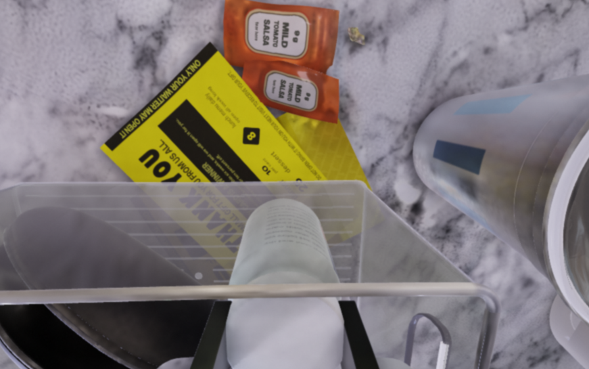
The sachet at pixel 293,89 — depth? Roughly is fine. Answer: The sachet at pixel 293,89 sits about 18 cm away.
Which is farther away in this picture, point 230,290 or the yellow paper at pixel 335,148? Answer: The yellow paper at pixel 335,148 lies farther out.
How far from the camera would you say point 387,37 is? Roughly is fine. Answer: Point 387,37 sits about 19 cm away.
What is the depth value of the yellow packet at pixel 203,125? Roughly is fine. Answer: The camera is 19 cm from the yellow packet at pixel 203,125.
